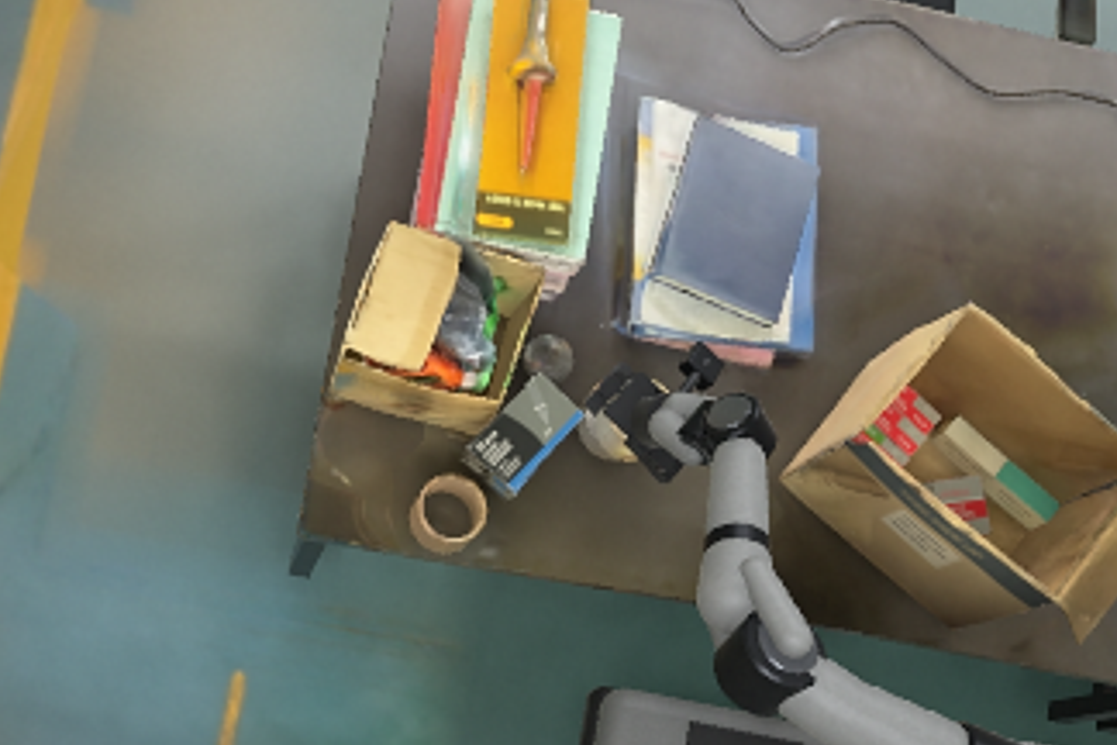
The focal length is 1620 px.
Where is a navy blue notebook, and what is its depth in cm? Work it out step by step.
Pixel: (701, 243)
Edge pixels: (669, 201), (799, 241)
Size in the image = √((799 - 669)² + (241 - 201)²) = 136 px
Physical size ≈ 18.4 cm
Distance from the camera = focal length × physical size / size in the image = 1620 × 18.4 / 136 = 219.2 cm
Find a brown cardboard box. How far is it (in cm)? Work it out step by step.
Pixel: (1035, 415)
Edge pixels: (858, 375), (1116, 596)
Size in the image = √((1116 - 858)² + (596 - 375)²) = 340 px
Physical size ≈ 41.6 cm
Distance from the camera = focal length × physical size / size in the image = 1620 × 41.6 / 340 = 198.2 cm
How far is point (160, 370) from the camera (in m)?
2.832
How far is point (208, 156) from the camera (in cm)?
289.9
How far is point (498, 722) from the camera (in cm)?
282.1
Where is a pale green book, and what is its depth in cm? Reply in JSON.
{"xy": [598, 122], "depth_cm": 199.8}
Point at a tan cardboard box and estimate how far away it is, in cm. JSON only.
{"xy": [398, 274], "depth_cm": 192.9}
